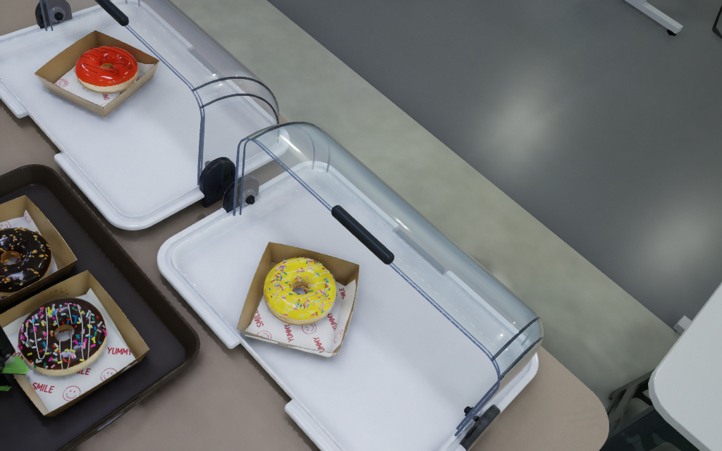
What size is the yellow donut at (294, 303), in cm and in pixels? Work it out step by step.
Physical size ≈ 9.5 cm
Opposite edges: (263, 291), (336, 291)
Size in the image = 336 - 263 = 73 px
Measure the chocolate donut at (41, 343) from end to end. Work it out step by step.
Physical size ≈ 9.3 cm
Opposite edges: (41, 304), (83, 368)
Size in the image = √((83 - 41)² + (368 - 304)²) = 77 px
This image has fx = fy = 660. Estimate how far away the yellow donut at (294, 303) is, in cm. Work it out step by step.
Distance = focal length × physical size / size in the image = 660 × 9.5 / 73 = 85.9 cm
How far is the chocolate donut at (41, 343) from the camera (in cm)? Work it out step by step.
Distance = focal length × physical size / size in the image = 660 × 9.3 / 77 = 79.7 cm
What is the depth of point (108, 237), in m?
0.870
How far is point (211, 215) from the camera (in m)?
0.915
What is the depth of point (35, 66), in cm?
106.9
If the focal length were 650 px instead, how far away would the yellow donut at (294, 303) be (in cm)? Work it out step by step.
Distance = focal length × physical size / size in the image = 650 × 9.5 / 73 = 84.6 cm
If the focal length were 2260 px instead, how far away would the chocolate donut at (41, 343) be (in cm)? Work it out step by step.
Distance = focal length × physical size / size in the image = 2260 × 9.3 / 77 = 273.0 cm
